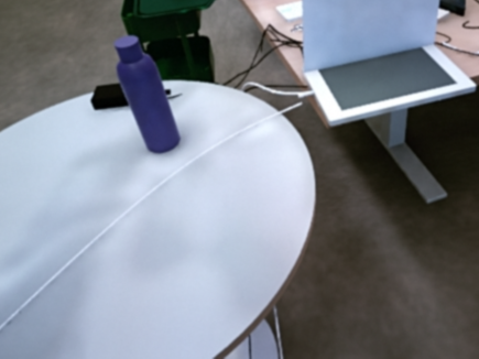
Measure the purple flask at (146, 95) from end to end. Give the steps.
Physical span ≈ 25.1 cm
Edge pixels: (123, 37), (168, 150)
Span in pixels = √((168 - 123)² + (150 - 37)²) = 122 px
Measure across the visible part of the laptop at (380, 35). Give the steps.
Physical span ≈ 36.3 cm
Edge pixels: (302, 53), (437, 23)
Span in pixels = √((437 - 302)² + (53 - 23)²) = 138 px
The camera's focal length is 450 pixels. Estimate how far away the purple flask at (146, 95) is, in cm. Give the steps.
Distance from the camera = focal length · physical span / span in pixels = 450 · 25.1 / 122 = 92.6 cm
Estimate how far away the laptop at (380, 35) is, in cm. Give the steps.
Distance from the camera = focal length · physical span / span in pixels = 450 · 36.3 / 138 = 118.4 cm
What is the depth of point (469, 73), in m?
1.13
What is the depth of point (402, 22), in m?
1.15
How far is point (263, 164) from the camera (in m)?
0.93
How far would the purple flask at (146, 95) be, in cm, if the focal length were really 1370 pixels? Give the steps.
Distance from the camera = focal length · physical span / span in pixels = 1370 · 25.1 / 122 = 281.9 cm
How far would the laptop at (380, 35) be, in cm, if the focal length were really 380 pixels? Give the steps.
Distance from the camera = focal length · physical span / span in pixels = 380 · 36.3 / 138 = 100.0 cm
